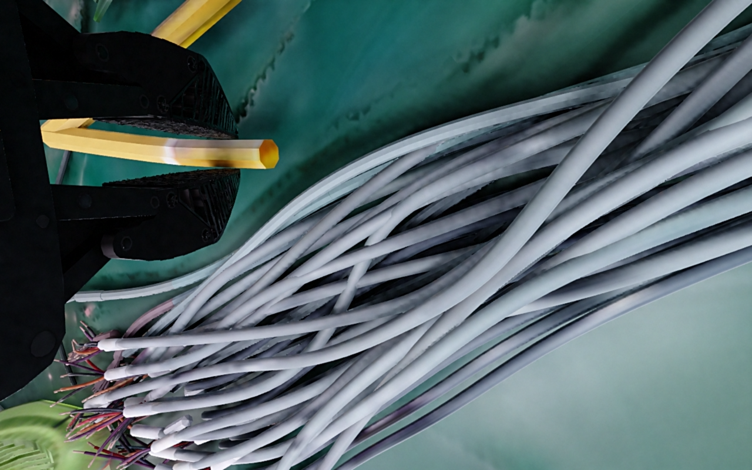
- the single grey cable @ (204, 273) offset from gripper (L/R) (inches; positive means left): +1.3
- the single grey cable @ (204, 273) camera distance (inches): 9.0
- wrist frame vert delta from the gripper's centerline to the single grey cable @ (204, 273) (inches; count up as positive): -2.8
